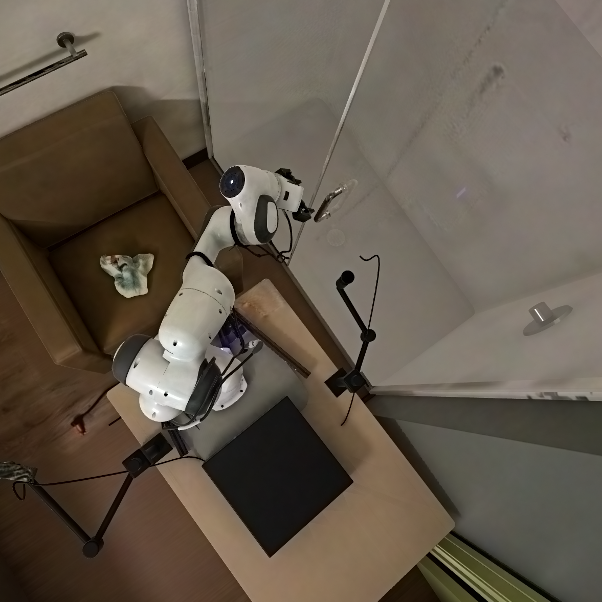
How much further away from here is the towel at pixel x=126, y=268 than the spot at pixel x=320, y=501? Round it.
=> 0.4 metres
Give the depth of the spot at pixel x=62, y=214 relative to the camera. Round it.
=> 1.8 metres
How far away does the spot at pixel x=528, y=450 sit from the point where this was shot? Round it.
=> 0.9 metres
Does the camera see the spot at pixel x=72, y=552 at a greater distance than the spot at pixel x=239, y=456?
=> yes
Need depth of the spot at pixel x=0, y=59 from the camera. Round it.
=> 1.3 metres
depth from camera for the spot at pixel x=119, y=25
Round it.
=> 1.5 metres
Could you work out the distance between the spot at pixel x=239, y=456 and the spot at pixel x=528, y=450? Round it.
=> 0.9 metres
